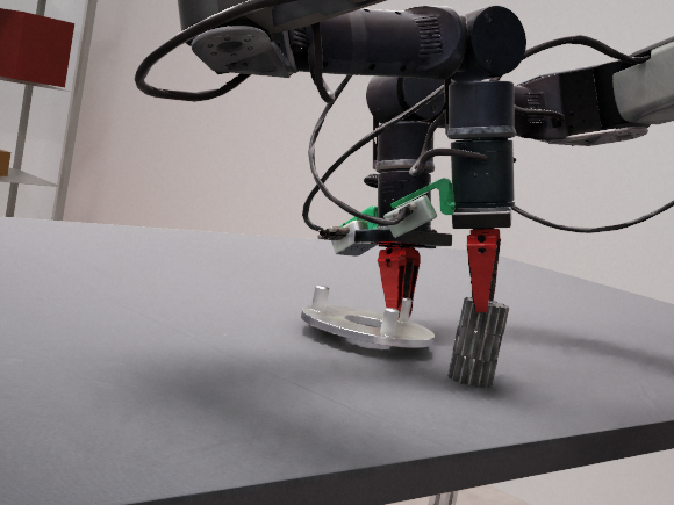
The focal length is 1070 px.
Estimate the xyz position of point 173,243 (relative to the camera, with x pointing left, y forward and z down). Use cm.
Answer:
(23.0, 151.3, -1.3)

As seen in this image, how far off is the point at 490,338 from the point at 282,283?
426 millimetres

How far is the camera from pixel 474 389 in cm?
97.2

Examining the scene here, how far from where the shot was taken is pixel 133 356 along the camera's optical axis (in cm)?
85.8

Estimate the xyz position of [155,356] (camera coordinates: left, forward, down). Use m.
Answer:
(0.148, 0.871, 0.085)

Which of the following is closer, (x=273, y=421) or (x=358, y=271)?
(x=273, y=421)

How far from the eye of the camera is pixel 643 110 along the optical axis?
3.922 feet

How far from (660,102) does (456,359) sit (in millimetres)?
405

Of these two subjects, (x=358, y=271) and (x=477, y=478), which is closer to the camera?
(x=477, y=478)

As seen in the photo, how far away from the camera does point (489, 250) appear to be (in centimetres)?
94.4

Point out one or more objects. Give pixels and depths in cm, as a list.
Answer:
- silver carrier plate (410, 336): 105.5 cm
- grey planetary gear (470, 375): 97.9 cm

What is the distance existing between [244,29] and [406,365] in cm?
39.4

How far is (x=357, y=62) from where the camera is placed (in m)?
0.91

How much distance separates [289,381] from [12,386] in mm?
237

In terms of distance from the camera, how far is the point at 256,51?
799 mm

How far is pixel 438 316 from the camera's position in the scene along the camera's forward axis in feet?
4.36

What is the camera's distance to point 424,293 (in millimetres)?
1498

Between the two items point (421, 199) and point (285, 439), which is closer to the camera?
point (285, 439)
